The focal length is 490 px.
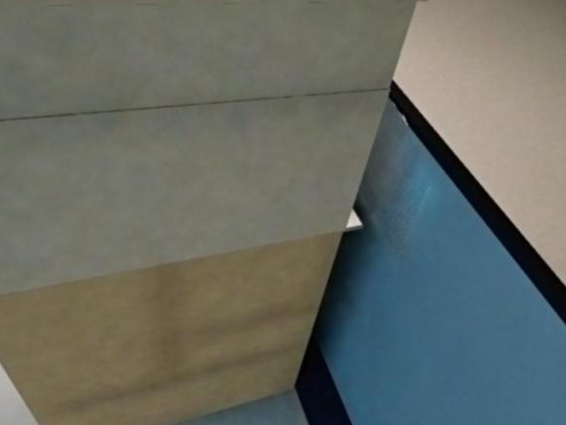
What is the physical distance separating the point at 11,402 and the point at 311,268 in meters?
0.901

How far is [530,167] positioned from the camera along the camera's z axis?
227.0 cm

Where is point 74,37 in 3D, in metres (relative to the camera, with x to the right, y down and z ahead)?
(-0.210, -0.176, 0.511)

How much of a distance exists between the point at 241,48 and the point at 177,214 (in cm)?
27.1

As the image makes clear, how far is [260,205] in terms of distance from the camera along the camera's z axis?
30.82 inches

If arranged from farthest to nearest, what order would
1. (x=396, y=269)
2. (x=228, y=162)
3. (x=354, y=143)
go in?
1. (x=396, y=269)
2. (x=354, y=143)
3. (x=228, y=162)

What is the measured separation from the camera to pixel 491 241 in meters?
0.710

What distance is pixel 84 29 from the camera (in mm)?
508

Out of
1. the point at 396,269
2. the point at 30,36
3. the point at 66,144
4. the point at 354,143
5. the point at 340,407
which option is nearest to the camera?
the point at 30,36

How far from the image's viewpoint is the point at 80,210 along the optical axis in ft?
2.201

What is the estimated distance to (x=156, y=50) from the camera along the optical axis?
21.57 inches

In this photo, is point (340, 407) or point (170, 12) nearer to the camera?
point (170, 12)

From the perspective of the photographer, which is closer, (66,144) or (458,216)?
(66,144)

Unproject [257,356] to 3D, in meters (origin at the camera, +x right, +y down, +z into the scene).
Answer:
(-0.059, 0.342, 1.168)

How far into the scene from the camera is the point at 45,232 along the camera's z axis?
26.72 inches

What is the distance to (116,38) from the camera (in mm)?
525

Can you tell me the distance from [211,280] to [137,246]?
0.567 feet

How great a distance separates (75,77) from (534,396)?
71.6 cm

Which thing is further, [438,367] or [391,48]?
[438,367]

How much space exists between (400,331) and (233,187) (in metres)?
0.504

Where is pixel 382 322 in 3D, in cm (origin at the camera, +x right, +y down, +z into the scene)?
(22.1, 24.4, 107.6)

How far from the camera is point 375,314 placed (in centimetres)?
110.1

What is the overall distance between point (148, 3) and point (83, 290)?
47.2 centimetres
